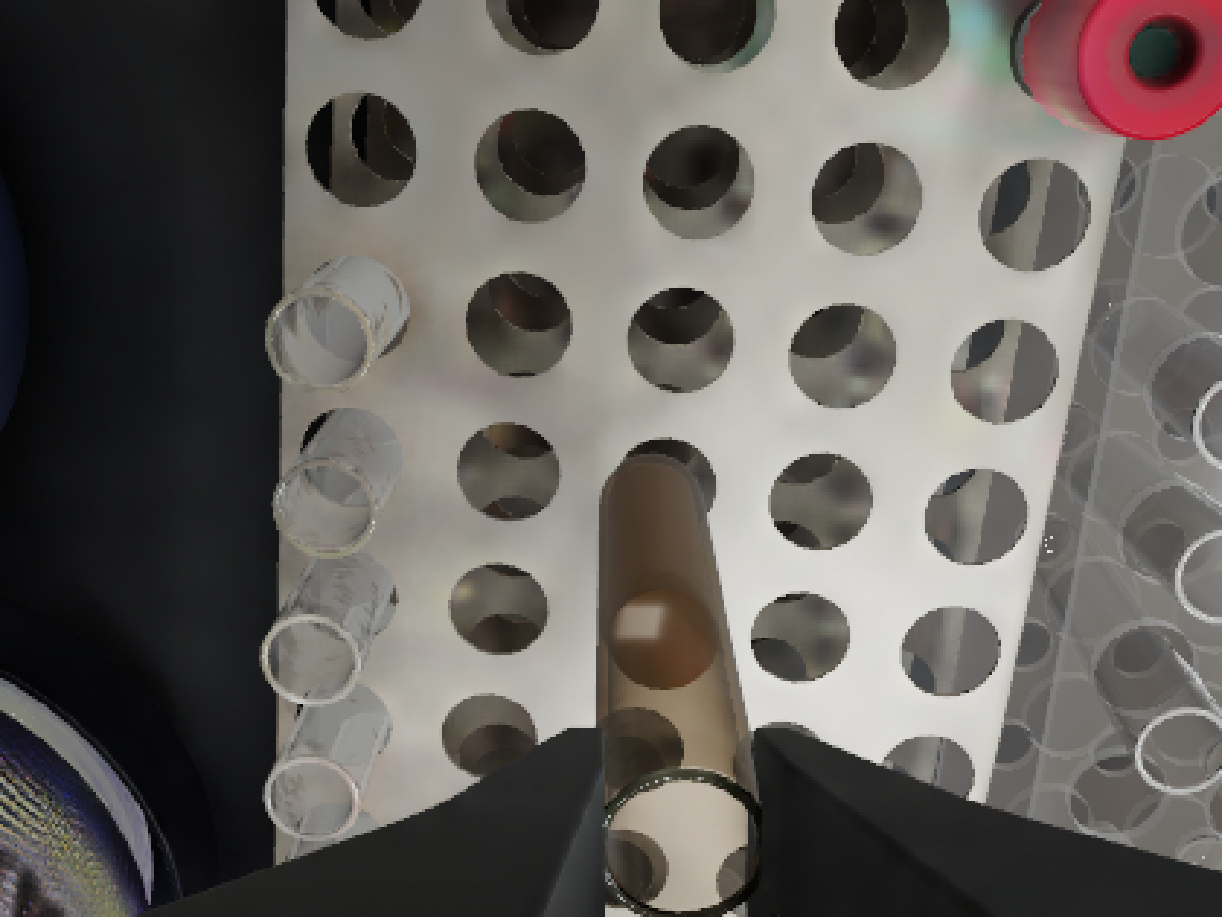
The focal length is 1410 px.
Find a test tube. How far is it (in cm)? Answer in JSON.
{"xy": [647, 606], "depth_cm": 11.5}
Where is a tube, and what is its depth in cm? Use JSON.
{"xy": [315, 778], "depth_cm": 18.1}
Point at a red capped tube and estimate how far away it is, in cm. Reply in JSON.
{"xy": [1080, 71], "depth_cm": 12.9}
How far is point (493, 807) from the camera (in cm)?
6.4
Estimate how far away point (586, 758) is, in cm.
8.0
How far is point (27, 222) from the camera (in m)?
0.226
